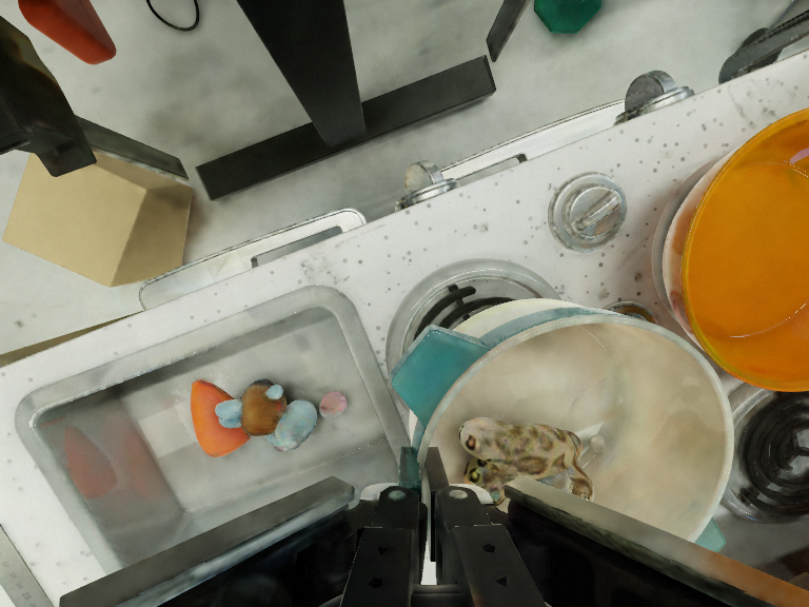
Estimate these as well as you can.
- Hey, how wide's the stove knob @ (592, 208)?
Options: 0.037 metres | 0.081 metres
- 0.037 metres
